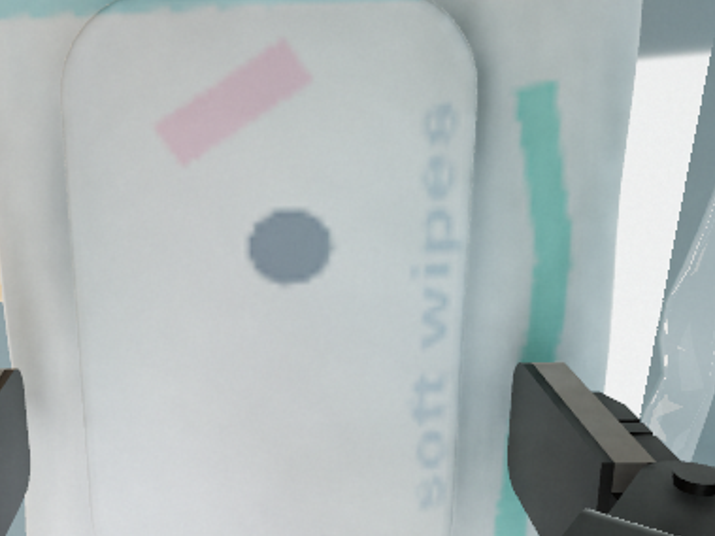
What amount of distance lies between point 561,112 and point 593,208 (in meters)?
0.017

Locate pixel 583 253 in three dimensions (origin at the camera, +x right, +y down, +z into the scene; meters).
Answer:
(0.036, -0.002, 0.154)

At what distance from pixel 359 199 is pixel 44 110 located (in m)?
0.052

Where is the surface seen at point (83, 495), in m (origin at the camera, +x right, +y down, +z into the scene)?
(-0.050, 0.041, 0.159)

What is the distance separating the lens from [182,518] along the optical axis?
0.510 feet

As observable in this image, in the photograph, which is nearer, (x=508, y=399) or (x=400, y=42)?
(x=400, y=42)

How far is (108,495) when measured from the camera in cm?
15.3

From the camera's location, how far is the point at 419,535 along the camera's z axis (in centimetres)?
16.0

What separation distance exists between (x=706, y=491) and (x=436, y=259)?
0.180 feet

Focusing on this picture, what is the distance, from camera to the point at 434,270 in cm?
14.7

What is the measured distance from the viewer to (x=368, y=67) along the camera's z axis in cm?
13.8

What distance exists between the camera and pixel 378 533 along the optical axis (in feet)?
0.521

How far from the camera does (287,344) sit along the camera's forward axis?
0.487 ft

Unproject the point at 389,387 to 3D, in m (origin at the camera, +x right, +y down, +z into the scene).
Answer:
(0.005, 0.020, 0.152)

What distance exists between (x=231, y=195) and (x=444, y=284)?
3.7 cm

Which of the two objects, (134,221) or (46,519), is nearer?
(134,221)

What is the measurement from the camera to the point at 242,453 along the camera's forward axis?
0.502 feet

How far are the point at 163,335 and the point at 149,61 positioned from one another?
0.044 metres

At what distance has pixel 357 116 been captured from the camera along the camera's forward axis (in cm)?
14.0
